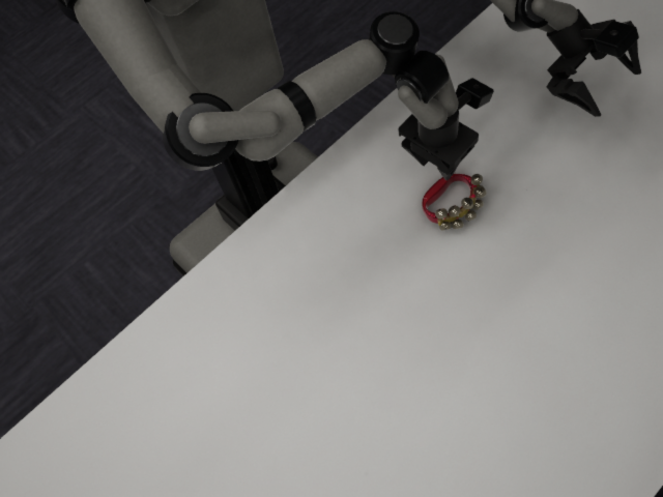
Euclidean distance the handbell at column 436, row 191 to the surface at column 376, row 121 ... 0.19 metres
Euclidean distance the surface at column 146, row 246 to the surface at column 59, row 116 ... 0.64 metres
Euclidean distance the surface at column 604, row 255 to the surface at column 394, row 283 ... 0.32 metres
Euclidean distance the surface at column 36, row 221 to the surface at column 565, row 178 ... 1.64 metres
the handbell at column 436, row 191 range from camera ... 1.16 metres
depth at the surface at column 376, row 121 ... 1.26 metres
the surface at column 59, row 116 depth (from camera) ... 2.36 metres
